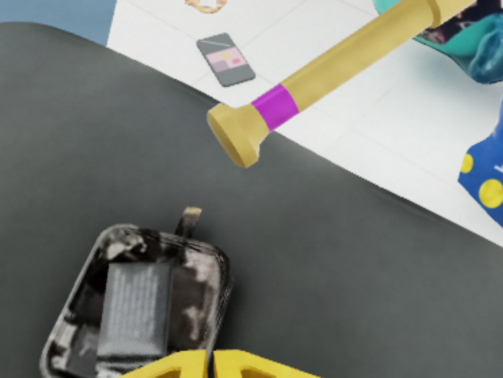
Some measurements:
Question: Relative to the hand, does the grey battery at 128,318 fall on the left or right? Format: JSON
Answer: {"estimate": "left"}

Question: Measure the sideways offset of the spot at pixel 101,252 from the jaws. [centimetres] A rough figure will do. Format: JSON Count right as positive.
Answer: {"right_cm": -3}

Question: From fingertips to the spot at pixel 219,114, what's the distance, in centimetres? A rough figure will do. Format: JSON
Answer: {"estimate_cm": 5}

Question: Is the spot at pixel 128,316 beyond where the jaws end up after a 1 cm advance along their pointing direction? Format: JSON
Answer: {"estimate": true}

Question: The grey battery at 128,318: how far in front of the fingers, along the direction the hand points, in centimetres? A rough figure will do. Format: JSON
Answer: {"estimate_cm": 2}

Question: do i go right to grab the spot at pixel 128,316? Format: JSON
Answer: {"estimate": false}

